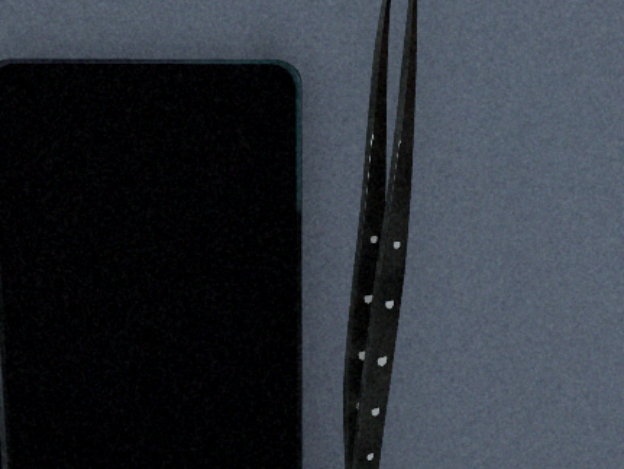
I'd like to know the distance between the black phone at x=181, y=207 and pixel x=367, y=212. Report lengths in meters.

I'd say 0.069 m.

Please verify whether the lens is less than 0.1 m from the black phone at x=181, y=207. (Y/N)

N

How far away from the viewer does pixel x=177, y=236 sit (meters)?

0.255 m, roughly.

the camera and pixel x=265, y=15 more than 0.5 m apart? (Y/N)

N

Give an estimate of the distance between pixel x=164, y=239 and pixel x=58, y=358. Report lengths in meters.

approx 0.045 m

